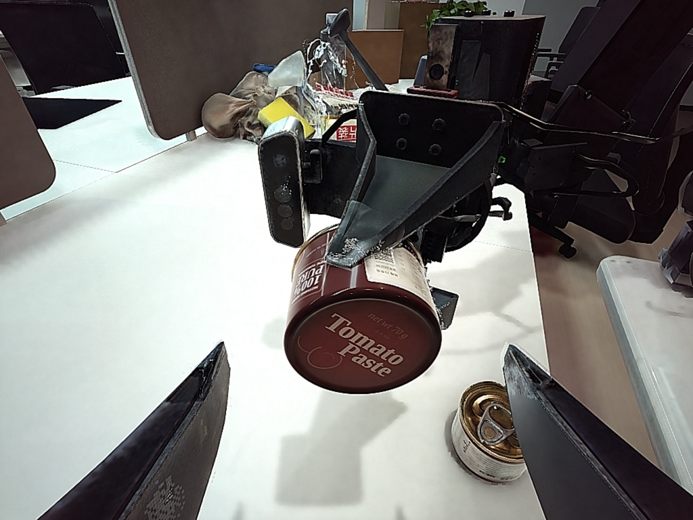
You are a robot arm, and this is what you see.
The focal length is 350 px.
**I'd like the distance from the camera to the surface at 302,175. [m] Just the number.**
0.202

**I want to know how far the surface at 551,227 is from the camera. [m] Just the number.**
1.711

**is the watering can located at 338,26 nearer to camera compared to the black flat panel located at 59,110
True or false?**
true

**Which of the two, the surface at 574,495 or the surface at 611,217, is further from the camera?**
surface at 611,217

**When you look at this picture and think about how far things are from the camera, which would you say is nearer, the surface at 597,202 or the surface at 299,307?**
surface at 299,307

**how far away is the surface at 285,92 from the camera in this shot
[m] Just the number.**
0.799

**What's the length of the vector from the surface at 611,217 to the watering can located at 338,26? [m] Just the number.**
1.303

